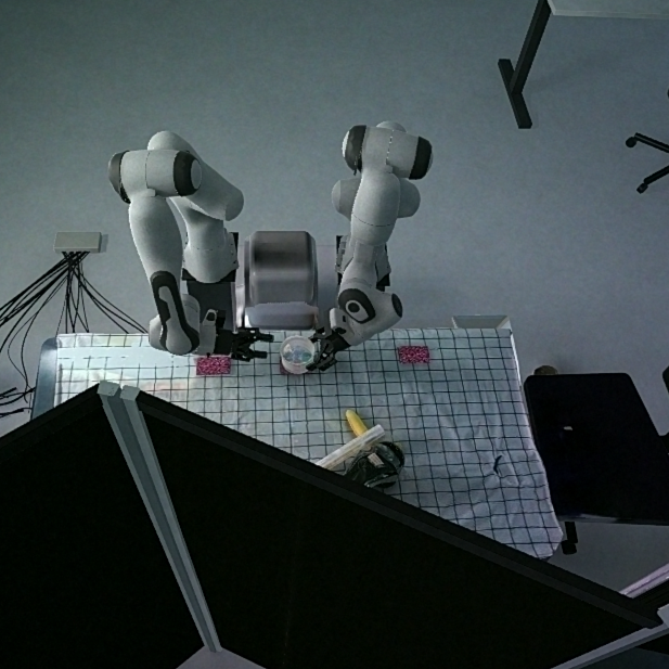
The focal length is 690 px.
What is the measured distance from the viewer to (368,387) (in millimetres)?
2021

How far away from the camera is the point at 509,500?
1862mm

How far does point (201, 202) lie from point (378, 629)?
1.175m

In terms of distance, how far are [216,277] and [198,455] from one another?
4.412 feet

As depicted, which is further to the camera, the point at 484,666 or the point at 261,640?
the point at 261,640

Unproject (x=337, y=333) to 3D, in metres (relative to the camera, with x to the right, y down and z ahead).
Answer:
(0.009, -0.003, 1.914)

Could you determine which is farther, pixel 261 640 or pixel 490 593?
pixel 261 640

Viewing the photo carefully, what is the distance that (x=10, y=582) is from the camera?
1.024m

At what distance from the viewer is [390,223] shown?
5.428ft

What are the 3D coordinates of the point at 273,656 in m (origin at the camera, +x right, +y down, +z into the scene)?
(-0.171, 0.907, 1.932)

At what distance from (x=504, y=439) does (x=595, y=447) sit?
47.8 centimetres

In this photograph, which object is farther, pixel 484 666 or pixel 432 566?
pixel 484 666

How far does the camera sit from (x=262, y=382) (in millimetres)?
2002

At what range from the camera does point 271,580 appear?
4.118 feet

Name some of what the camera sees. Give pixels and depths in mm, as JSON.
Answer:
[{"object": "pink rectangular block", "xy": [213, 365], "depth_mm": 2013}]

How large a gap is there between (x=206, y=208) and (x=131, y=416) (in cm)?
113.2

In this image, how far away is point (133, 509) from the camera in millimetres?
1120

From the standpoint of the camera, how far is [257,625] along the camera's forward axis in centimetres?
166.3
